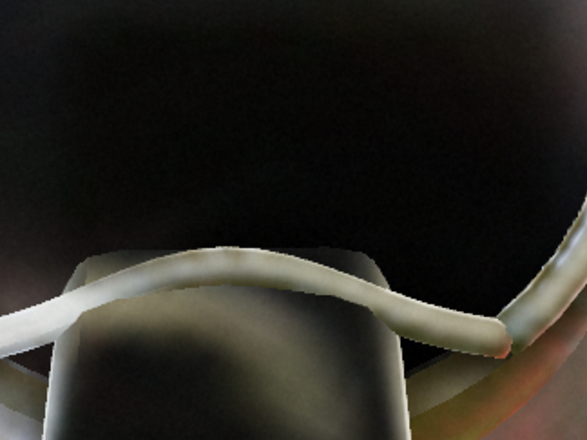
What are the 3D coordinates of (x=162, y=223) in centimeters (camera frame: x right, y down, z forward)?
(-1.2, 0.0, 11.9)

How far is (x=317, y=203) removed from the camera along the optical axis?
4.74 inches

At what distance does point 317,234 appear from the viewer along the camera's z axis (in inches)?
4.70

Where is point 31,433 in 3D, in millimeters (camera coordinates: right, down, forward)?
(-22, 18, 116)

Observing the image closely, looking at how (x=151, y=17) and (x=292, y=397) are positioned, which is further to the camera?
(x=151, y=17)

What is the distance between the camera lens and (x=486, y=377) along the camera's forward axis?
0.118 metres

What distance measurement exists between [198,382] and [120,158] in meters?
0.025

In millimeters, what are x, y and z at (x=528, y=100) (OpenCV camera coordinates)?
(22, -11, 127)

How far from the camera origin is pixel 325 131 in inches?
4.85

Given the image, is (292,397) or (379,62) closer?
(292,397)

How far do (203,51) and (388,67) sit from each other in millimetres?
17

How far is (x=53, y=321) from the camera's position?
113 mm

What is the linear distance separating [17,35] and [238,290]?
3.4 cm

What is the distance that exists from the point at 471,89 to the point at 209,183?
0.086 feet

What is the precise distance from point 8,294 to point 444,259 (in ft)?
0.126

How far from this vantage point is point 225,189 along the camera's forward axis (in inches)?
4.75

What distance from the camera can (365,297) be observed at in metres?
0.114

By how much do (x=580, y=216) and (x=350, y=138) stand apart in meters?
0.022

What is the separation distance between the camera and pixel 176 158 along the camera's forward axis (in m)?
0.122

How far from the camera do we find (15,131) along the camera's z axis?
0.404 ft
